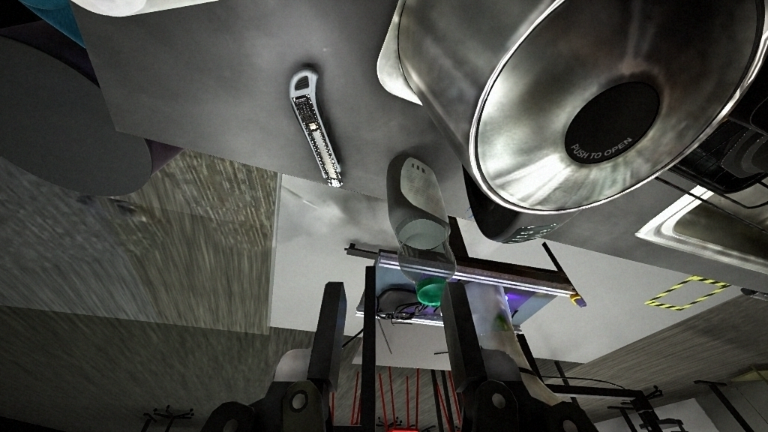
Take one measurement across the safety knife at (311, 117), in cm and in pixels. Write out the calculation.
Actual size ~ 15.3 cm
Opposite edges: (300, 68), (327, 182)
Apparent size = sqrt((327 - 300)**2 + (182 - 68)**2) = 117 px
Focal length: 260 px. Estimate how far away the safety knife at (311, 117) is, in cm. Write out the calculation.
Distance = focal length * actual size / apparent size = 260 * 15.3 / 117 = 34.0 cm
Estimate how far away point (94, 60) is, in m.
0.302
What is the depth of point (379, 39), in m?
0.294
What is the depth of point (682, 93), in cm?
10.5
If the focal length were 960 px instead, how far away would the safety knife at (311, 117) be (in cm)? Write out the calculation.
Distance = focal length * actual size / apparent size = 960 * 15.3 / 117 = 125.5 cm
